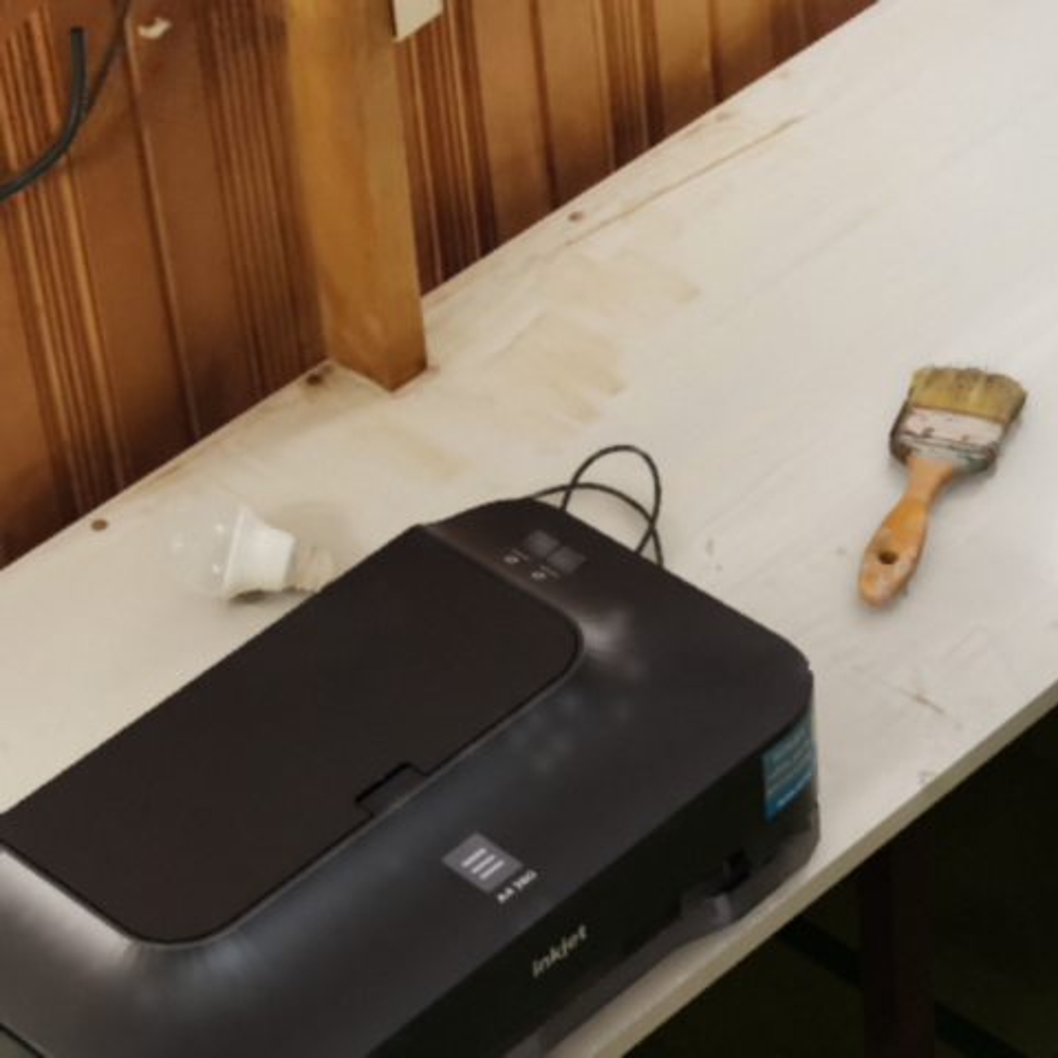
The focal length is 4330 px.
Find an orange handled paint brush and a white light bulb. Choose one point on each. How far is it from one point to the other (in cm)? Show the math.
Orange handled paint brush: at (948, 417), depth ≈ 248.2 cm
White light bulb: at (245, 560), depth ≈ 238.9 cm
Offset across the image ≈ 40.1 cm
Depth offset = 248.2 - 238.9 = 9.3 cm
Straight-line distance = √(offset across the image² + depth offset²) = √(40.1² + 9.3²) = 41.2 cm
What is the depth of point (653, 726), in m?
2.155
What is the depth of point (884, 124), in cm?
273.9
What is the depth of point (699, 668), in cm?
218.6
